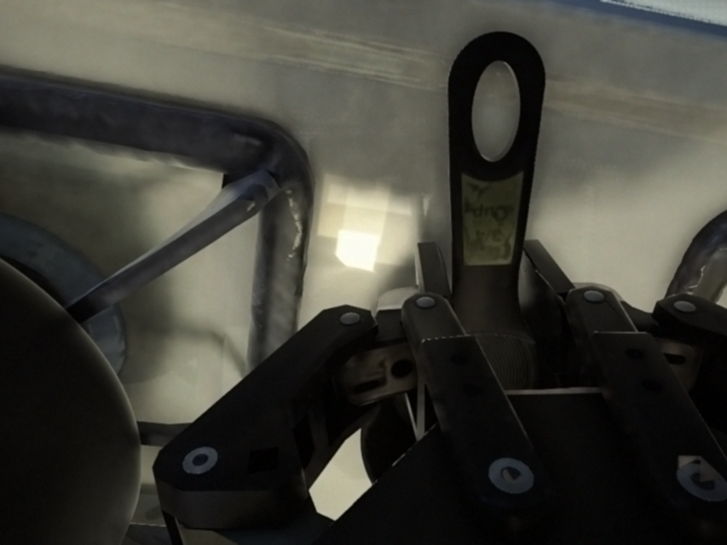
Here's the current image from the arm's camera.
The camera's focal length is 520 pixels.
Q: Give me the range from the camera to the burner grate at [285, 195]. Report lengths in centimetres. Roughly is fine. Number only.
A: 17
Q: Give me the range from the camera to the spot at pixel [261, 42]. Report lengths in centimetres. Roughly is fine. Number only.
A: 16
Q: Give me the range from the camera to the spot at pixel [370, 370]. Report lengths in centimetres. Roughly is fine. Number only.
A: 12
